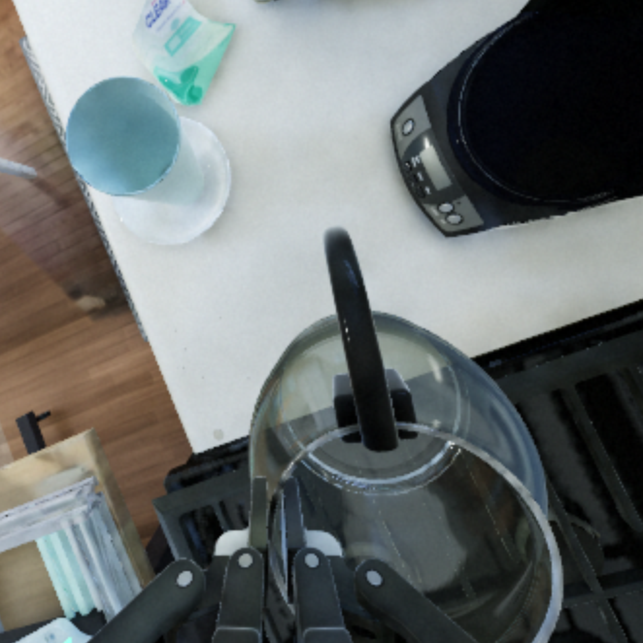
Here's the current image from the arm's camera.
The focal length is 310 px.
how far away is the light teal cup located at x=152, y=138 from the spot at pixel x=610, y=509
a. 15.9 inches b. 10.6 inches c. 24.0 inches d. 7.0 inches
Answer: c
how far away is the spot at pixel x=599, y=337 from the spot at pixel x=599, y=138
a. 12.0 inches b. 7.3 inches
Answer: b
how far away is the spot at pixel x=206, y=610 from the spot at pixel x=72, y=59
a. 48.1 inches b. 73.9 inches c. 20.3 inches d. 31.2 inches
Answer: c
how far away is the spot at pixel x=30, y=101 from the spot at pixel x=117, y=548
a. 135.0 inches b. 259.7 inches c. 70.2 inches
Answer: c
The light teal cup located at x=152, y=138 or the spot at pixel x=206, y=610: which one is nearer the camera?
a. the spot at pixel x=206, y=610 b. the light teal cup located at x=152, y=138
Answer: a
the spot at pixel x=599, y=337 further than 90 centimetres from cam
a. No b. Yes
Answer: a
